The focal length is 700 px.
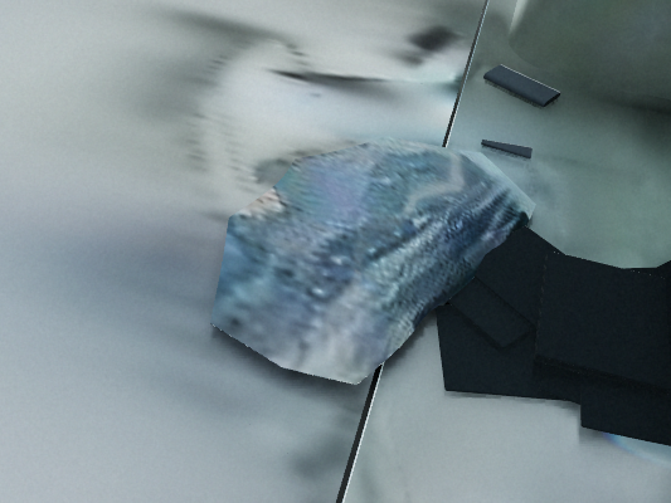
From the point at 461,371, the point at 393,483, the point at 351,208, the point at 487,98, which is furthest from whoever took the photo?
the point at 487,98

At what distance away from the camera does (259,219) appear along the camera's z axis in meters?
0.20

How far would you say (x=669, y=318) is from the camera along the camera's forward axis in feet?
0.63

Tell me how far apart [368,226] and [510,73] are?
128mm

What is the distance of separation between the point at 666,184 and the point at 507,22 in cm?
12.4

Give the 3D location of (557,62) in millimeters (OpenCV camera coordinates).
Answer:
(94, -80, 298)

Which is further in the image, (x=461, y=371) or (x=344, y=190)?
(x=344, y=190)

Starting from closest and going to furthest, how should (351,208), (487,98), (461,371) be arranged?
(461,371) → (351,208) → (487,98)

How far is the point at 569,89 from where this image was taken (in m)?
0.29

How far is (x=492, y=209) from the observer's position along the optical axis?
0.695ft

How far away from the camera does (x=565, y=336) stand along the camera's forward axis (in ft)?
0.58

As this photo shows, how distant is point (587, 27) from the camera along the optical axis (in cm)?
29.0

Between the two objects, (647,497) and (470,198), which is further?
(470,198)

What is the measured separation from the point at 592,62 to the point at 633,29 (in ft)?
0.06

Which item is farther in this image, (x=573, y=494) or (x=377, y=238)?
(x=377, y=238)

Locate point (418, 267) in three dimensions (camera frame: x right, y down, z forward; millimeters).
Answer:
(23, 4, 190)

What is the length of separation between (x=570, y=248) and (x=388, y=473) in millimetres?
100

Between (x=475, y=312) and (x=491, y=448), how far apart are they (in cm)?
3.8

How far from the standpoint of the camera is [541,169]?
24.6 centimetres

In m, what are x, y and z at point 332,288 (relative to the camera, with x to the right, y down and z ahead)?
(-0.001, 0.010, 0.182)

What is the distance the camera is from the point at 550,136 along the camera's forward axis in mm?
262

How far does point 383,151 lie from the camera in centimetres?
23.4

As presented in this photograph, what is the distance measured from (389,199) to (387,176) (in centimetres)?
1.4
